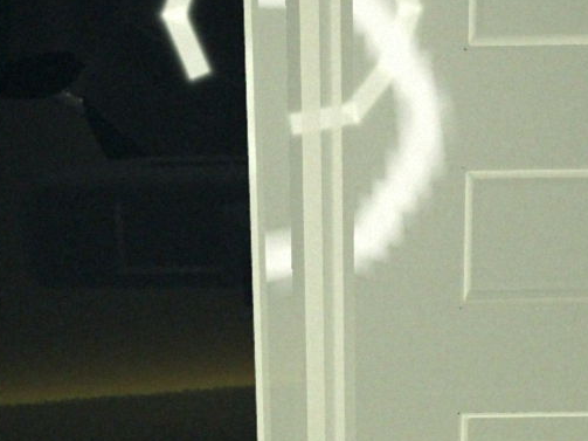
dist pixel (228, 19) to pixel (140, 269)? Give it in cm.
4.8 cm
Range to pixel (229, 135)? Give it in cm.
13.2 cm
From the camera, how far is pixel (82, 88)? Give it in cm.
13.2 cm
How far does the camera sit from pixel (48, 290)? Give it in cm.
14.0 cm
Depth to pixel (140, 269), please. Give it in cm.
13.8 cm
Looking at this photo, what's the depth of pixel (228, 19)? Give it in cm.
12.8 cm
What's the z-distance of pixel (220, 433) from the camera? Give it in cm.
14.4 cm
